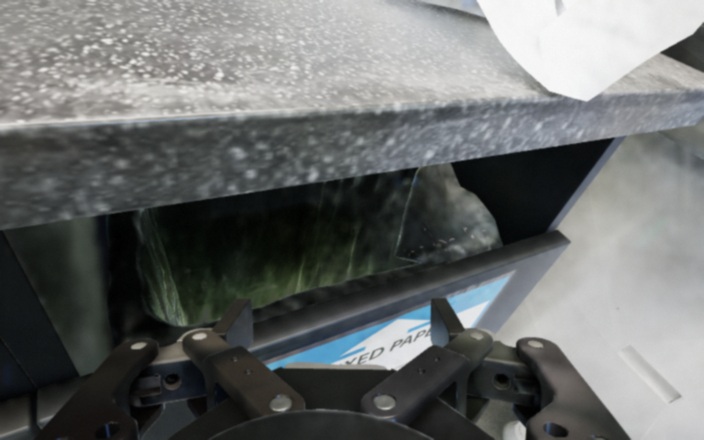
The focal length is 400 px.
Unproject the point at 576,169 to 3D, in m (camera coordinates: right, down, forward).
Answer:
(0.215, -0.049, 0.381)

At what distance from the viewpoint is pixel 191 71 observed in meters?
0.14

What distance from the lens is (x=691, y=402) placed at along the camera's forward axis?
648mm

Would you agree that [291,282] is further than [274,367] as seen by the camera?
Yes

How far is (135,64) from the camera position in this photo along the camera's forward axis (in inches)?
5.29

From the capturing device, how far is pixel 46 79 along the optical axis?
0.12 m

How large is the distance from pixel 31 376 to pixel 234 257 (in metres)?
0.55

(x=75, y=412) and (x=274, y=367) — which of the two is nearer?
(x=75, y=412)

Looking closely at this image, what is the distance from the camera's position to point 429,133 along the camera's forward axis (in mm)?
175

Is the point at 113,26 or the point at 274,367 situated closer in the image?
the point at 113,26

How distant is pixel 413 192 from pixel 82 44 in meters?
0.35

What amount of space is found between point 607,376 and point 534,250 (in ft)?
1.83

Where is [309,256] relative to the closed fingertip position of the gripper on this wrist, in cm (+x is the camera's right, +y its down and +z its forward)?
(-7.9, 2.7, 57.9)

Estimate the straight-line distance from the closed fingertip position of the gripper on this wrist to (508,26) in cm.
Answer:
16.7

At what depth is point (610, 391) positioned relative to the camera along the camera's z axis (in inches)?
30.10

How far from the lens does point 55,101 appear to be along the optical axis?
4.32 inches

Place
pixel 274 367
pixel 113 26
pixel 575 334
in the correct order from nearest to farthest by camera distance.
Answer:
pixel 113 26, pixel 274 367, pixel 575 334

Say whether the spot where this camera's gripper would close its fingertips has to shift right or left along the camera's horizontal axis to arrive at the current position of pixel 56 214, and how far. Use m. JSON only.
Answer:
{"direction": "left", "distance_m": 0.084}

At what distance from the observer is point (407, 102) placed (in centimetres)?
15.7

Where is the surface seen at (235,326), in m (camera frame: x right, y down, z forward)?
(-0.048, 0.043, 0.161)

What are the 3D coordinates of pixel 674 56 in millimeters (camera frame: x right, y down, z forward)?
(385, -196, 474)

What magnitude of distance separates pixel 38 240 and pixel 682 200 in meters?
0.79

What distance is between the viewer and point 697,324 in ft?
2.04

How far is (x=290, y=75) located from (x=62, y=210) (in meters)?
0.09

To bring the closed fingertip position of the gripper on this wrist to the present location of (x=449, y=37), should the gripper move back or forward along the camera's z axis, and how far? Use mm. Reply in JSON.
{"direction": "forward", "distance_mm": 37}

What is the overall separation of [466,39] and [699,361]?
27.63 inches

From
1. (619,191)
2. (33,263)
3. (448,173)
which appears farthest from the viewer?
(619,191)
